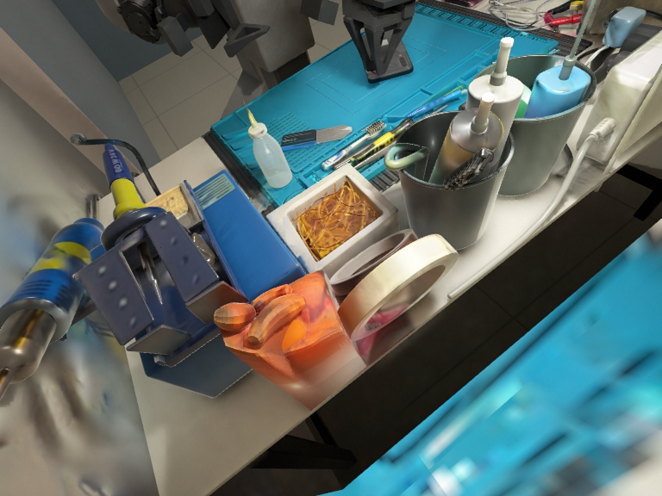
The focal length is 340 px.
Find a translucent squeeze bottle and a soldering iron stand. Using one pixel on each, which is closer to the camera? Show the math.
Translucent squeeze bottle: pixel (279, 176), depth ≈ 44.9 cm
Soldering iron stand: pixel (179, 328), depth ≈ 25.2 cm
Depths: 25.2 < 44.9
Closer: soldering iron stand
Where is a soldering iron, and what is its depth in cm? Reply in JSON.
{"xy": [124, 201], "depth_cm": 25.5}
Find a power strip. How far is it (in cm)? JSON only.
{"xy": [621, 92], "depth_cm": 31.2}
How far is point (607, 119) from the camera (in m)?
0.334
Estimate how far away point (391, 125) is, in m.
0.477
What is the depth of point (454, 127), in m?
0.243
